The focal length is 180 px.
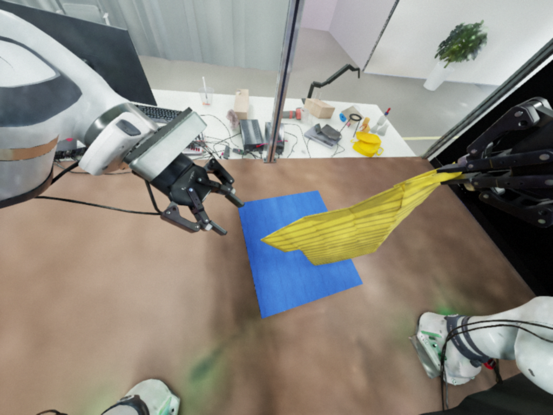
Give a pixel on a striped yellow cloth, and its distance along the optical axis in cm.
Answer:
(319, 236), 43.0 cm

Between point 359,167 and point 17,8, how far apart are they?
174.8 centimetres

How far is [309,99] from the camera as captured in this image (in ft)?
4.553

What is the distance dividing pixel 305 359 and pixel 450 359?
0.511 m

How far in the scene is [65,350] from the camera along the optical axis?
55.8 centimetres

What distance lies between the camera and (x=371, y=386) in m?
0.623

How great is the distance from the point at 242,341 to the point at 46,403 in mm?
543

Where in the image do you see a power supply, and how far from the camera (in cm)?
[254,136], 112.0 cm

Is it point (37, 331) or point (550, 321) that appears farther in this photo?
point (37, 331)

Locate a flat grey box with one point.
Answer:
[318, 139]

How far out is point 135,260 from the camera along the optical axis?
0.715m

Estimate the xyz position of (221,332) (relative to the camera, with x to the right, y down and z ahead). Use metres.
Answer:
(-0.195, 0.444, 0.638)

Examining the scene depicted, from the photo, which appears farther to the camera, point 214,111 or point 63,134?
point 214,111

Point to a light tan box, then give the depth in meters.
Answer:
(241, 106), 1.206 meters

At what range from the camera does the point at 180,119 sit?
0.237 meters

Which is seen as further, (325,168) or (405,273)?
(325,168)

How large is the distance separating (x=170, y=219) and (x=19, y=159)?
0.152 metres

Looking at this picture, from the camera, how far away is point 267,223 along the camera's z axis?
2.547 feet

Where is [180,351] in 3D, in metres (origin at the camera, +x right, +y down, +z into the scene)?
(-0.320, 0.478, 0.596)

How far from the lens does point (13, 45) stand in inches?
6.64

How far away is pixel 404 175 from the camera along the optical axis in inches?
48.12
